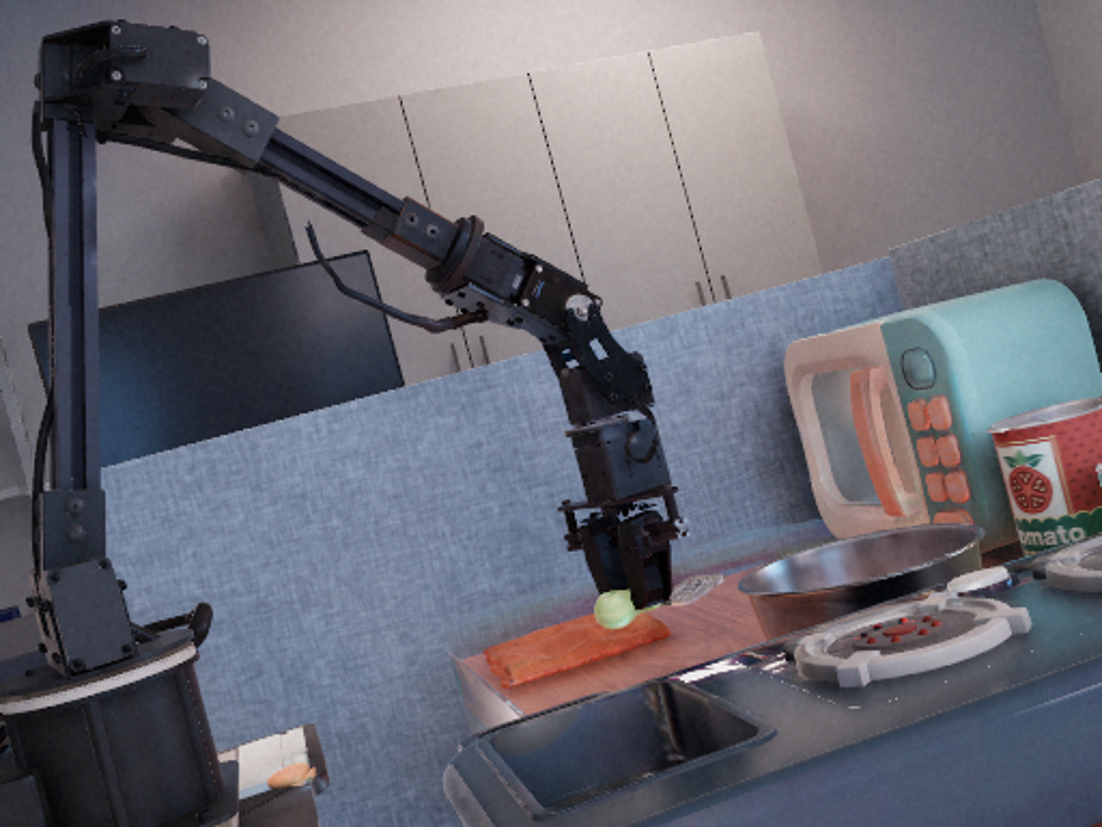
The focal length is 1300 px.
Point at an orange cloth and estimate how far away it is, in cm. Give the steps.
Pixel: (586, 642)
Endpoints: (491, 669), (654, 618)
Size in the image = sqrt((654 - 491)^2 + (669 - 618)^2) = 171 px
Physical size: about 10.7 cm
Distance = focal length * physical size / size in the image = 1300 * 10.7 / 171 = 81.3 cm
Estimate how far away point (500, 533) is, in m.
1.000
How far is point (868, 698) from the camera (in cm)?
42.8
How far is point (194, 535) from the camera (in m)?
0.996
